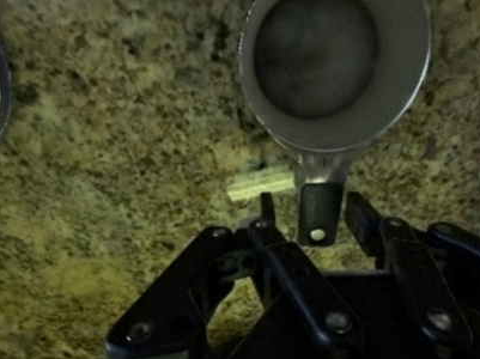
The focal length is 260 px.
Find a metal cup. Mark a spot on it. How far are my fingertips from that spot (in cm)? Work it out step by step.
Where the fingertips would meet: pixel (308, 205), depth ≈ 16.5 cm
Metal cup: pixel (305, 48), depth ≈ 15.7 cm
Forward = object depth - fingertip depth = 15.7 - 16.5 = -0.8 cm
Right of the fingertips ≈ -0.3 cm
Down from the fingertips ≈ -9.5 cm
Distance = √(forward² + right² + down²) = √((-0.8)² + (-0.3)² + (-9.5)²) = 9.5 cm
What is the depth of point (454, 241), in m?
0.104
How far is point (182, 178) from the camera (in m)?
0.193
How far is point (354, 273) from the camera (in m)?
0.090
